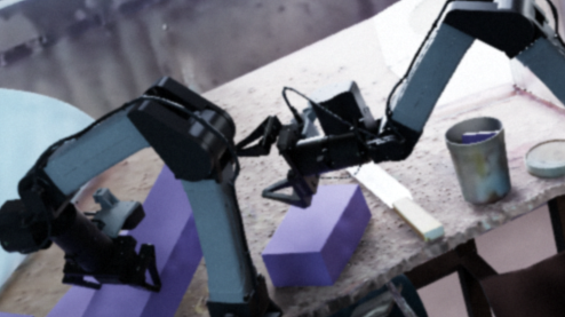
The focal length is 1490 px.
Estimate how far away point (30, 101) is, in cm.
258.8
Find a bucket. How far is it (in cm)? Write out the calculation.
Location: (490, 165)
Endpoints: (471, 118), (488, 204)
Apparent span = sqrt((488 - 471)^2 + (204 - 118)^2) = 88 px
Actual span: about 14.5 cm
Depth = focal length * actual span / apparent span = 1490 * 14.5 / 88 = 245.5 cm
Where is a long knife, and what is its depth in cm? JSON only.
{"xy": [404, 203], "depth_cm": 238.6}
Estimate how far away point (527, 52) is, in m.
2.072
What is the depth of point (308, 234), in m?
2.292
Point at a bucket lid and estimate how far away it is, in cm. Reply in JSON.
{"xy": [560, 153], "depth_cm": 240.6}
